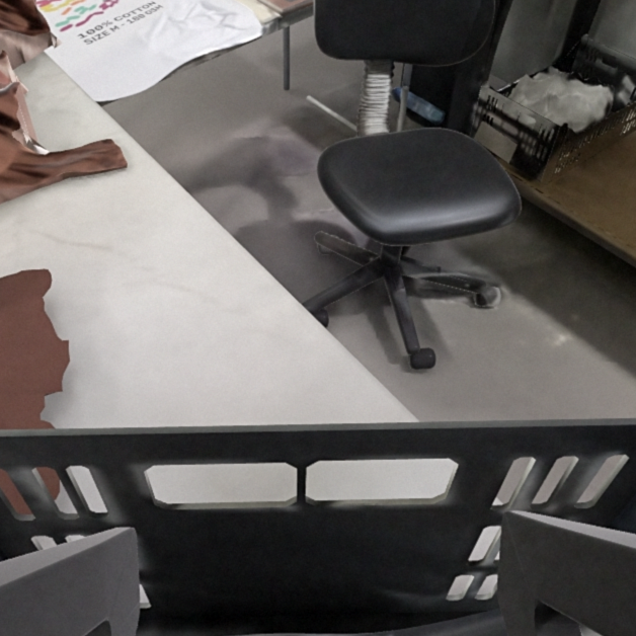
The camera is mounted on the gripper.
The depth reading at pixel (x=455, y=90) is 1.85 m.
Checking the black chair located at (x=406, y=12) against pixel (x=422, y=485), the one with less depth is pixel (x=422, y=485).
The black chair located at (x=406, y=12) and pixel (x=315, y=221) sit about 0.63 m from each other.
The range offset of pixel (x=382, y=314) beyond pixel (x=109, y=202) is 1.15 m.
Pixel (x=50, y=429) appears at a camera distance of 0.20 m.
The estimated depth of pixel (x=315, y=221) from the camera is 1.93 m.
